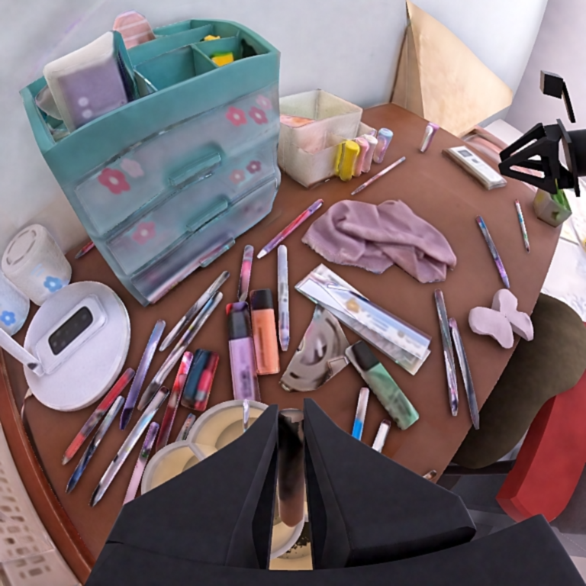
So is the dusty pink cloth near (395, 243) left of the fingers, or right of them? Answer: Right.
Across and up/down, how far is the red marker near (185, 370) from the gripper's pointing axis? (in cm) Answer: 11.0 centimetres to the left and 8.0 centimetres down.
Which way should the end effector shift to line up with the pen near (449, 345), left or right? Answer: Right.
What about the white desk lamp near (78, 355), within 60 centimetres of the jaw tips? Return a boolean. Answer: True
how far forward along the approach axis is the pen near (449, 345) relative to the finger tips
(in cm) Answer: 18.5 centimetres.
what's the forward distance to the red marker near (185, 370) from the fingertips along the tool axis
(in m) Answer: 0.162 metres.
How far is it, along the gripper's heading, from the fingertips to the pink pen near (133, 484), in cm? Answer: 7.0 centimetres.
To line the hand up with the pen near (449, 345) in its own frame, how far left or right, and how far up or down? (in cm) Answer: 17.8 centimetres to the right and 6.6 centimetres down.
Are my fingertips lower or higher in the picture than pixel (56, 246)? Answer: Lower.
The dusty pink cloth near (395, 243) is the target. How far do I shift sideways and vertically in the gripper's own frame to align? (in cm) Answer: 13.7 centimetres to the right and 3.6 centimetres up.
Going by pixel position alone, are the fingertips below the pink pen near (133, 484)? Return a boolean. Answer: False.
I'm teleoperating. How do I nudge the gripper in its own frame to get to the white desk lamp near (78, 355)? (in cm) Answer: 24.2 centimetres to the left, 6.8 centimetres down and 14.9 centimetres forward.
